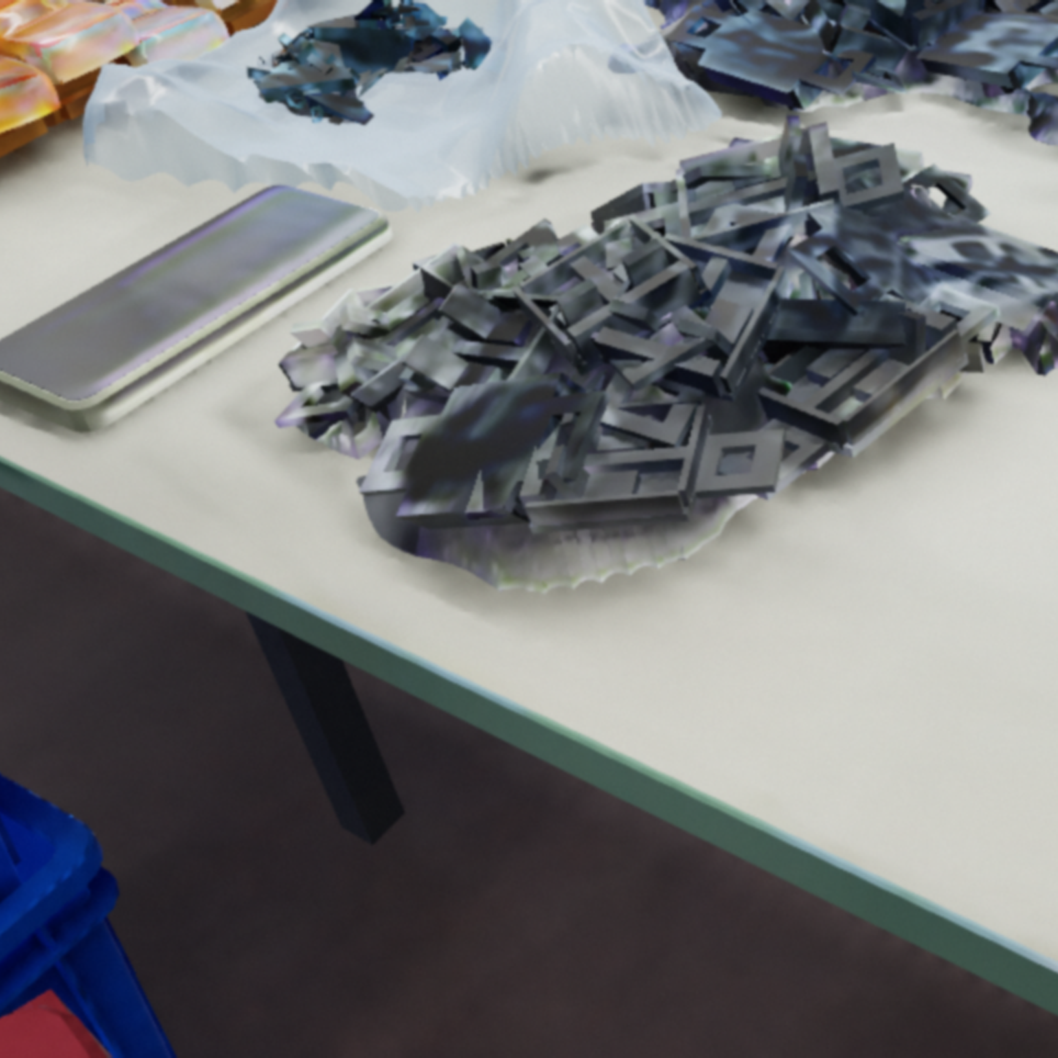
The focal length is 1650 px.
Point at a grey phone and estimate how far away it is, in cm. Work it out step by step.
Pixel: (118, 371)
Endpoints: (13, 405), (362, 205)
Apparent size = sqrt((362 - 13)**2 + (405 - 205)**2) = 402 px
Real size ~ 16.1 cm
Distance = focal length * real size / apparent size = 1650 * 16.1 / 402 = 66.1 cm
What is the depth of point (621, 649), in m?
0.458
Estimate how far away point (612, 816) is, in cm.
136.8
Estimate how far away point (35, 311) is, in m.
0.685
